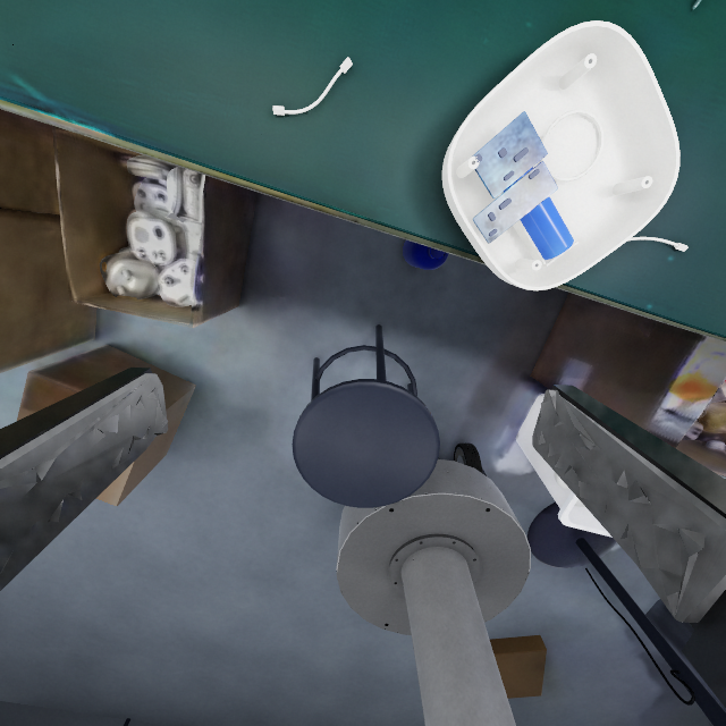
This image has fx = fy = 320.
1. What is the distance between the camera and the stool at (343, 435)? Tell me briefly.
About 25 in from the camera.
2. How much more remote from the camera is the spot at (228, 591) than the spot at (627, 317)? Tell me briefly.
Looks like 25 in.
3. I need to know which of the spot at (301, 618) and the spot at (473, 309) is farther from the camera. Tell me briefly.
The spot at (301, 618).
4. Estimate the distance that separates the stool at (343, 435) and the spot at (627, 317). Tell me briefly.
Somewhere around 28 in.
5. What is the distance between the camera and the spot at (246, 441)? Tell me briefly.
45 in or so.
6. Can you tell if the spot at (478, 141) is more than 3.4 in away from the camera? (yes/no)
Yes.
7. I'd like the distance from the camera to the spot at (393, 579). Tell me briefly.
35 in or so.
8. If I drew a straight line from the spot at (228, 591) to the spot at (246, 441), how long would it be? Answer in a sentence.
That's roughly 30 in.
